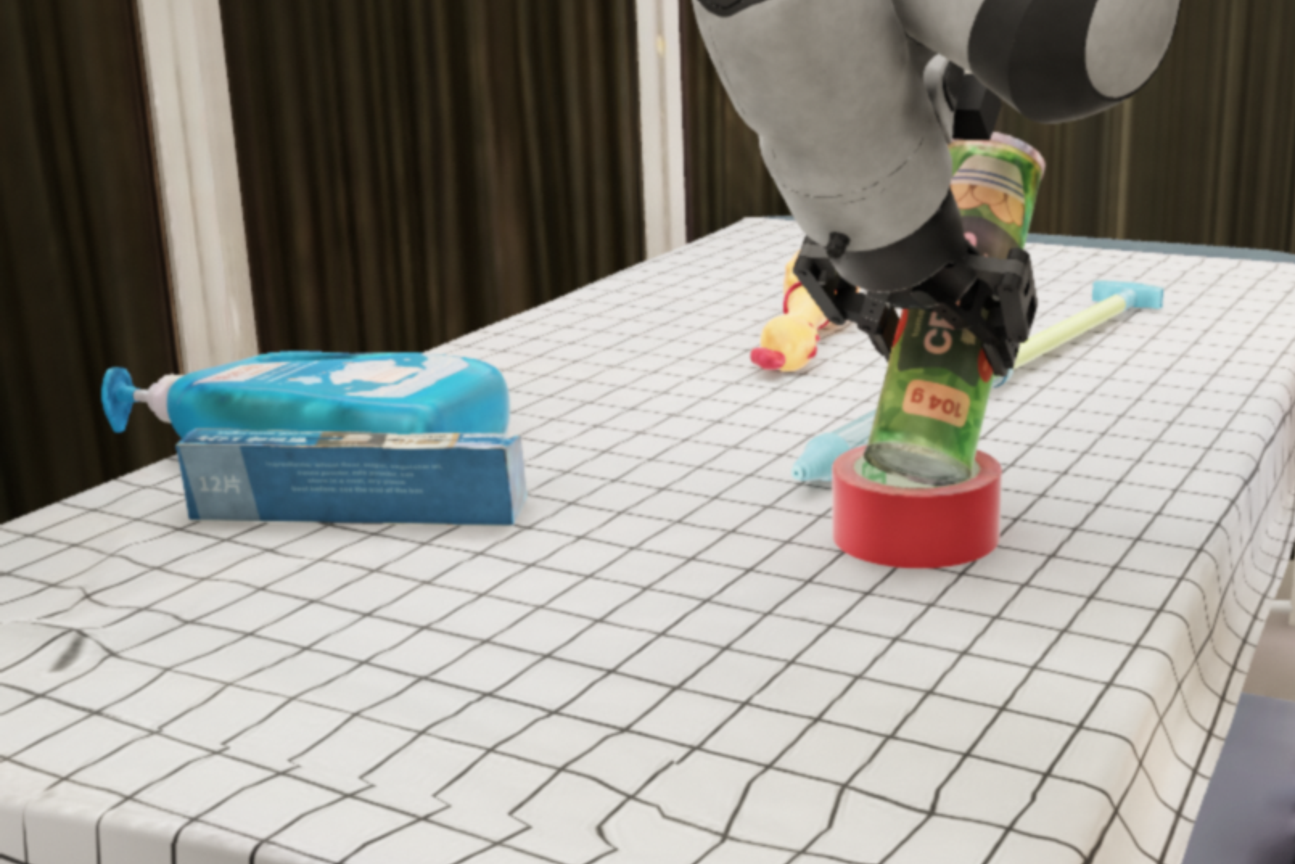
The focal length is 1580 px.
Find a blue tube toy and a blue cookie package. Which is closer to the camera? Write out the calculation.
Blue tube toy: at (1064, 332), depth ≈ 135.7 cm
Blue cookie package: at (420, 494), depth ≈ 96.7 cm
Depths: 96.7 < 135.7
Answer: blue cookie package
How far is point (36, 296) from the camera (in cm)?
125.3
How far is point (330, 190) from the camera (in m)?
1.856
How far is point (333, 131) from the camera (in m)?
1.839
